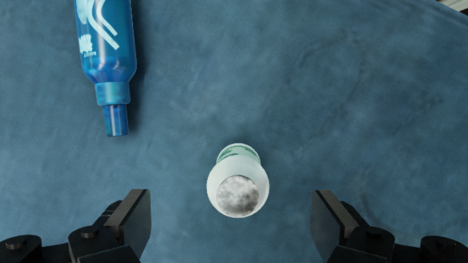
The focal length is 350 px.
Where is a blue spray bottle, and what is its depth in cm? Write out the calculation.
Pixel: (114, 39)
Edges: (80, 53), (135, 48)
Span in pixels = √((135 - 80)² + (53 - 48)²) = 55 px
Real span ≈ 4.0 cm
Distance = focal length · real span / span in pixels = 350 · 4.0 / 55 = 25.5 cm
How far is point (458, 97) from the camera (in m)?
0.295
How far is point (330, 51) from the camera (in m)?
0.293
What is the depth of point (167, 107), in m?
0.299
